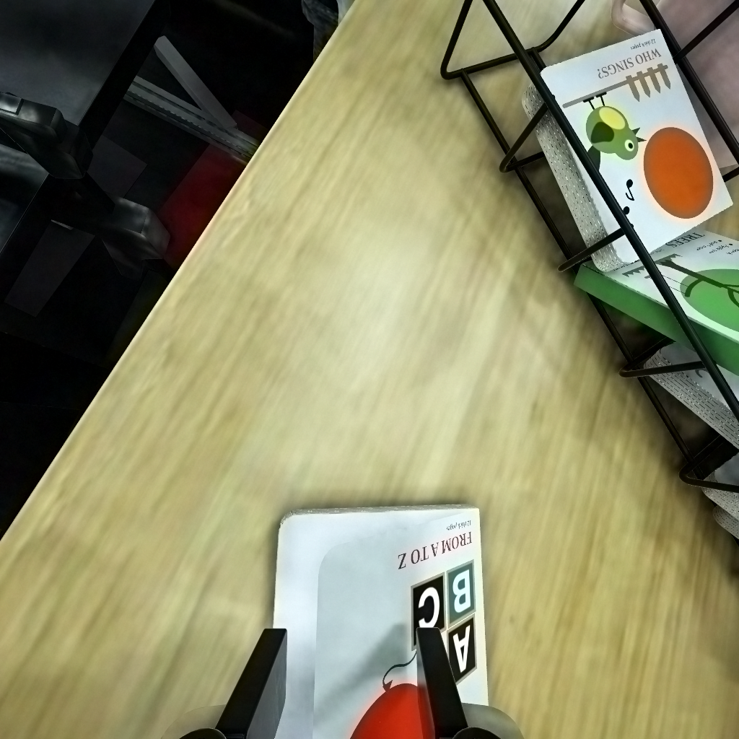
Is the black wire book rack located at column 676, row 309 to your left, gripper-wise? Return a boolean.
false
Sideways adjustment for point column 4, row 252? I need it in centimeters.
19.6 centimeters to the left, roughly.
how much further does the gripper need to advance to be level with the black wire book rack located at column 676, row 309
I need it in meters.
Around 0.025 meters to go.
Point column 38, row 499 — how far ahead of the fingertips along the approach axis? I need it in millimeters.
Estimated 20 millimeters.
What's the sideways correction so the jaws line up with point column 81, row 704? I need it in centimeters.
About 10.0 centimeters to the left, I think.
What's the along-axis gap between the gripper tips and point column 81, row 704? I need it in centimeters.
Point column 81, row 704 is 2.3 centimeters ahead.
